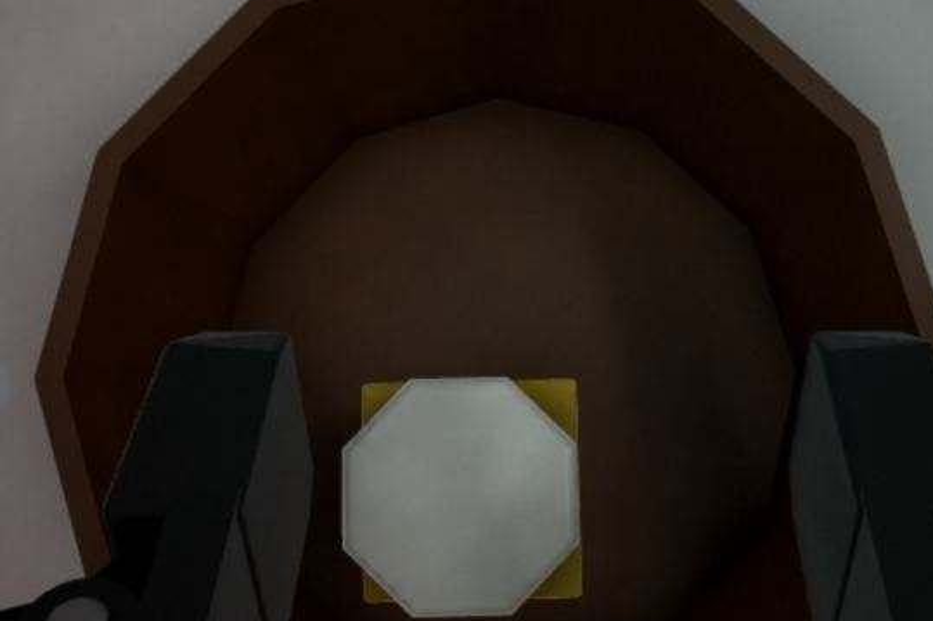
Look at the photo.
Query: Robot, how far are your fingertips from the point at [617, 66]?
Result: 7.1 centimeters.
